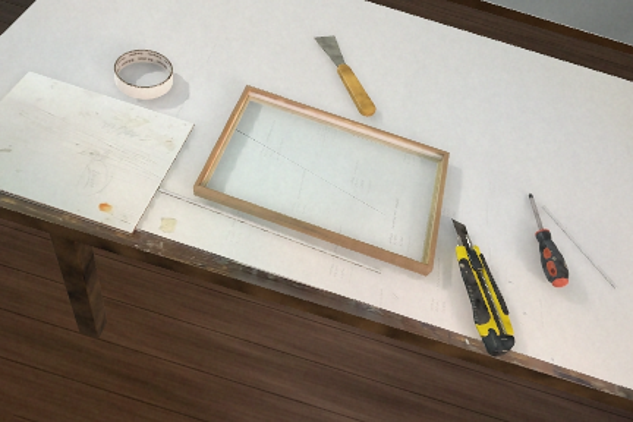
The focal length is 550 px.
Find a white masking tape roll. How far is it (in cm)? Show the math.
Position in the image: (141, 54)
Edges: (114, 74), (172, 74)
Span in the image = 172 - 114 = 58 px
True span ≈ 8.6 cm
Distance from the camera = focal length · true span / span in the image = 550 · 8.6 / 58 = 81.6 cm
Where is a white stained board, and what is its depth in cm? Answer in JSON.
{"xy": [94, 173], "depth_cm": 70.5}
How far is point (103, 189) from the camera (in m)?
0.692
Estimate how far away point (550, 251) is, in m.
0.721
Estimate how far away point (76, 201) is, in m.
0.676
